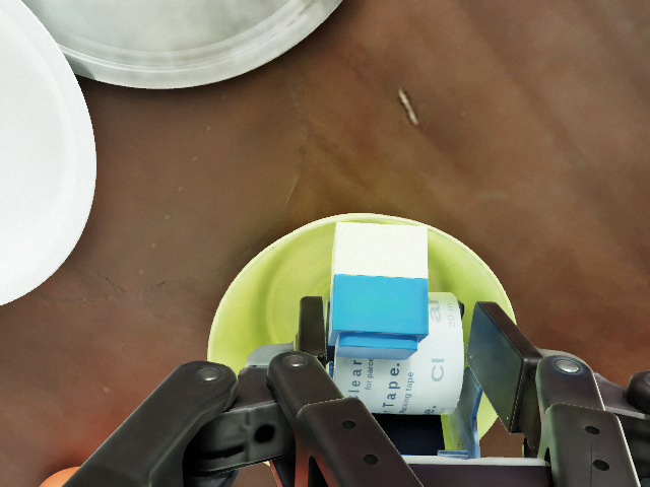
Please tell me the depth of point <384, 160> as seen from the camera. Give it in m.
0.236m.
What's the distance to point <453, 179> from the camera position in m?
0.240m.
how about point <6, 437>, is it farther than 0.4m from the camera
No.
